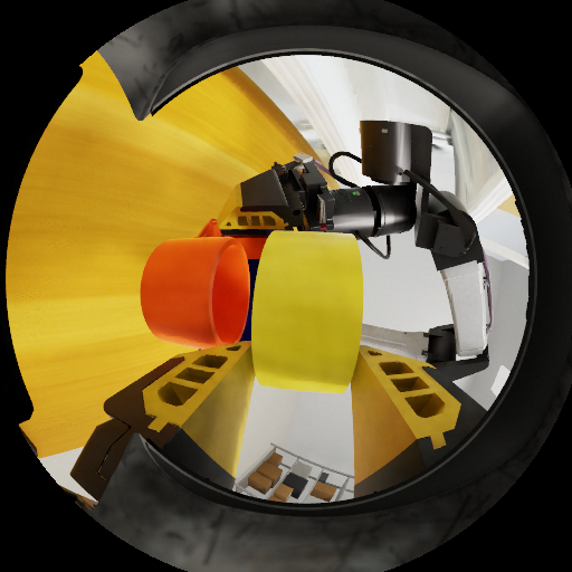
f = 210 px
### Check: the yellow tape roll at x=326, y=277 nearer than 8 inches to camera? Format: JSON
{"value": true}

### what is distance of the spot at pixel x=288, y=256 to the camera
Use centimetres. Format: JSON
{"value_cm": 9.2}

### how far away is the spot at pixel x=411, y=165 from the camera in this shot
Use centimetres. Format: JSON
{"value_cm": 14.6}

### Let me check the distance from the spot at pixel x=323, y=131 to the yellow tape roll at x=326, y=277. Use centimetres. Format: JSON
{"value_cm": 33.5}

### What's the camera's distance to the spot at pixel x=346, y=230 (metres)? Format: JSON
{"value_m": 0.182}

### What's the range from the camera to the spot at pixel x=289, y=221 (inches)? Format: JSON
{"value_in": 6.2}

